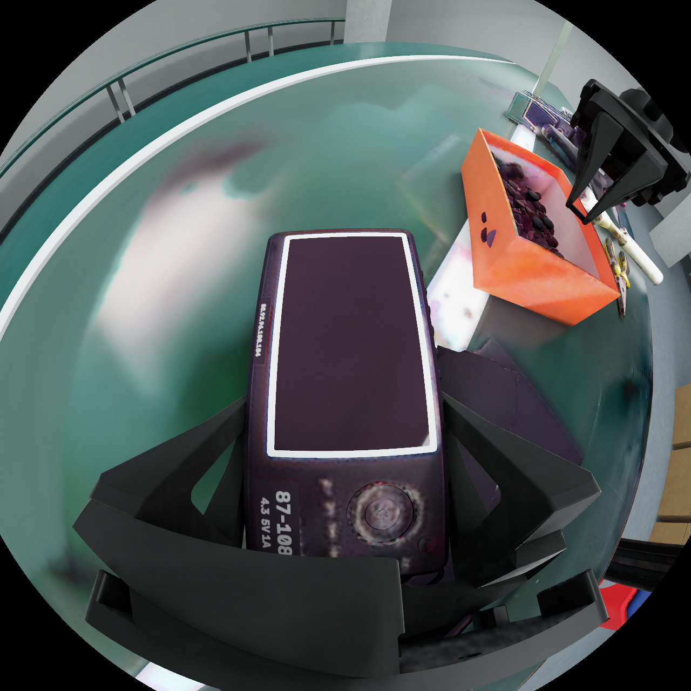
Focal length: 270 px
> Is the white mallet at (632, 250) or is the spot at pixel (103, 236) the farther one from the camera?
white mallet at (632, 250)
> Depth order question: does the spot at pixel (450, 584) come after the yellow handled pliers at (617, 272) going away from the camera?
no
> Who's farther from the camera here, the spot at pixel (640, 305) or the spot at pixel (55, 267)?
spot at pixel (640, 305)
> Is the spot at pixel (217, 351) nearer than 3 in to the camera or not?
no
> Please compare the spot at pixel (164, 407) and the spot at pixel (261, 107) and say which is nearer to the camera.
spot at pixel (164, 407)
